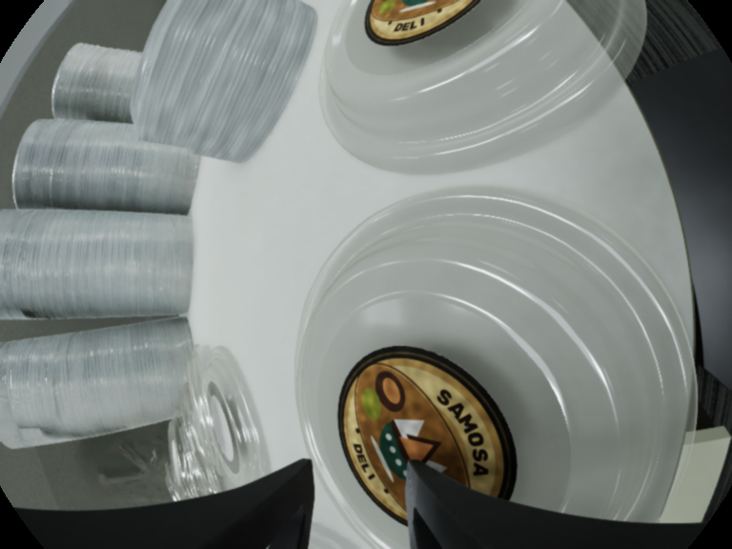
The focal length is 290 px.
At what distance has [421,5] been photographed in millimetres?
71

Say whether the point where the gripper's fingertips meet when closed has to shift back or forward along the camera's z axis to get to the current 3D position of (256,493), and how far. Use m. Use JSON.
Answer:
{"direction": "back", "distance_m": 0.031}

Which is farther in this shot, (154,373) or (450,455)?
(154,373)

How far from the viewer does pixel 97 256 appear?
24.8cm

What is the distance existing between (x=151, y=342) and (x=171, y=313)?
0.059 m

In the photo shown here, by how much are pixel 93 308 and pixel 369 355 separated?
0.395 m

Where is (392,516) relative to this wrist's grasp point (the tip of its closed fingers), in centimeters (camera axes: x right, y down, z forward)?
(1.1, 2.4, 0.7)

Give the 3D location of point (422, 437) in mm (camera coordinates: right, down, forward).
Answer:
(15, 44, 69)

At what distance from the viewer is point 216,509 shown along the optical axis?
0.028m

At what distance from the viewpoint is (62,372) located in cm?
20.0

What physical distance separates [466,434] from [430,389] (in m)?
0.015

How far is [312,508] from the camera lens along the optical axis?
61 mm

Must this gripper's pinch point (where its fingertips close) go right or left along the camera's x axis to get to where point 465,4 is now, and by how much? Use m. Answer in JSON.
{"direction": "right", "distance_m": 0.033}

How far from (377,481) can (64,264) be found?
396 mm

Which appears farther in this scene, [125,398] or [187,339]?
[187,339]

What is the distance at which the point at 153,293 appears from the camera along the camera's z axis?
12.26 inches

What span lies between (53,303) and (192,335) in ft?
0.684

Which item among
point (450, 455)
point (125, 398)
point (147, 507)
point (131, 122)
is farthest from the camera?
point (131, 122)

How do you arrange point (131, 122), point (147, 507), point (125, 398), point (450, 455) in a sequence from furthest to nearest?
point (131, 122)
point (125, 398)
point (450, 455)
point (147, 507)

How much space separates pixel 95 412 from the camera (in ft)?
0.725

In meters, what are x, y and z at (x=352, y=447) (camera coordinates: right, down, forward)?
(-0.005, 0.060, 0.090)

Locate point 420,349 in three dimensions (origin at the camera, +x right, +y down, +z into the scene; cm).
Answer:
(1.4, 1.9, 7.2)

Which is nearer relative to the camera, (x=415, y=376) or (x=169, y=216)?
(x=415, y=376)

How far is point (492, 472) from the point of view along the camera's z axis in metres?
0.054

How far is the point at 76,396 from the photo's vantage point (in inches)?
8.06

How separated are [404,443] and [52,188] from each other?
489mm

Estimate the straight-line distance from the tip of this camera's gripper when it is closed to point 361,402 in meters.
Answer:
0.025
